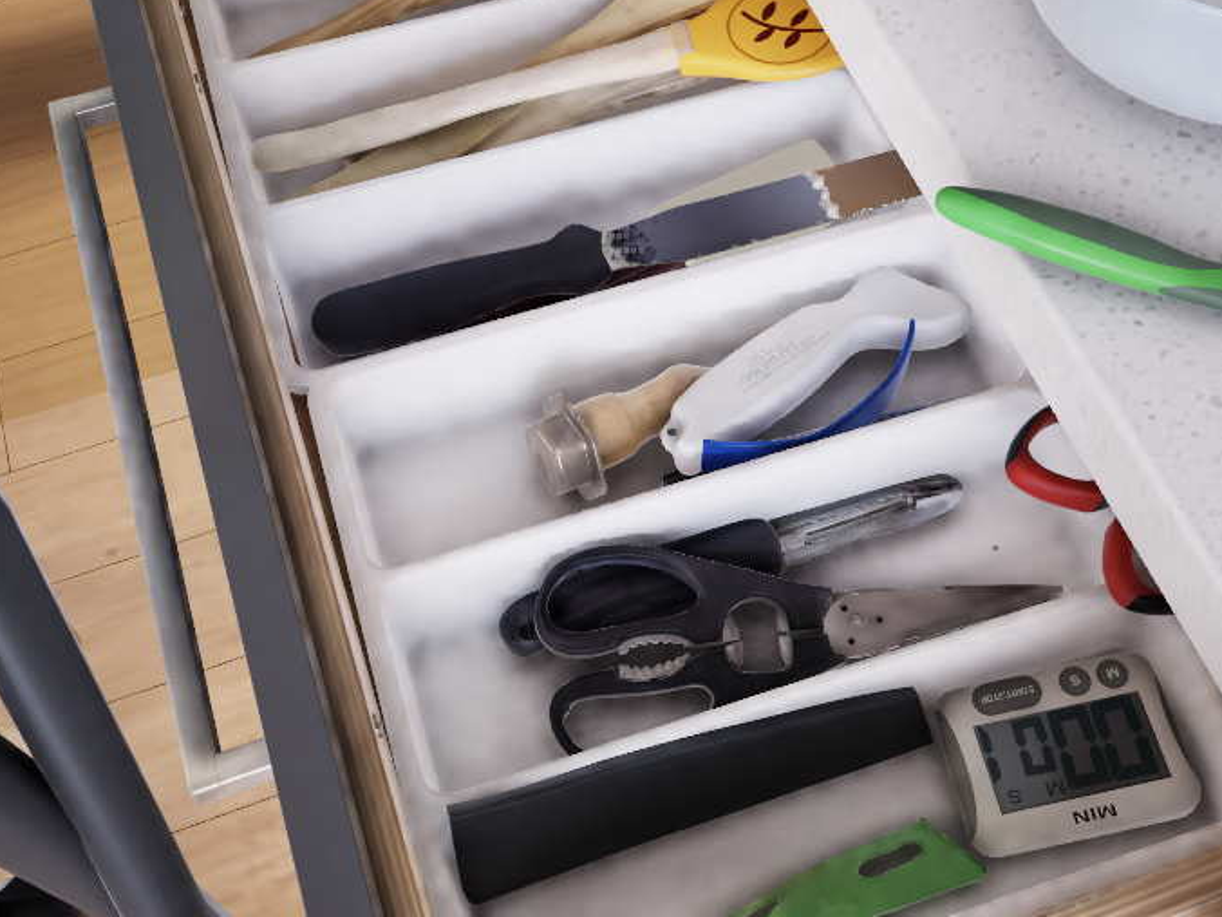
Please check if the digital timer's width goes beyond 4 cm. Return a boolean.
true
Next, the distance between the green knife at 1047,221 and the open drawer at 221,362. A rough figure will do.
about 29 cm
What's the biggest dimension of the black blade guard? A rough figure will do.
about 17 cm
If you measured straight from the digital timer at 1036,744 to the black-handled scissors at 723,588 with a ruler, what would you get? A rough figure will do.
about 13 cm
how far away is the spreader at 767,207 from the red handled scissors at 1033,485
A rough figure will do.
about 19 cm
